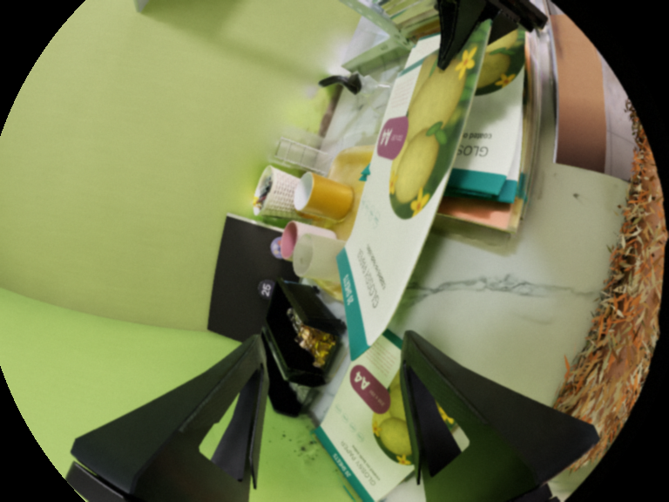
Relative to the camera, the gold mug seen at [316, 197] sits at a depth of 46.1 centimeters.
Measured point to point, the clear acrylic stand seen at [315, 161] and the black organizer bin seen at [301, 297] are 34.5 centimeters apart.
From where the picture was taken, the photo paper pack seen at [395, 244] is about 21.5 centimeters away.
The black organizer bin seen at [301, 297] appears at a camera distance of 51.1 centimeters.
The photo places the clear acrylic stand seen at [315, 161] at a depth of 60.4 centimeters.
Point [113, 161] has a depth from the camera of 41.1 centimeters.
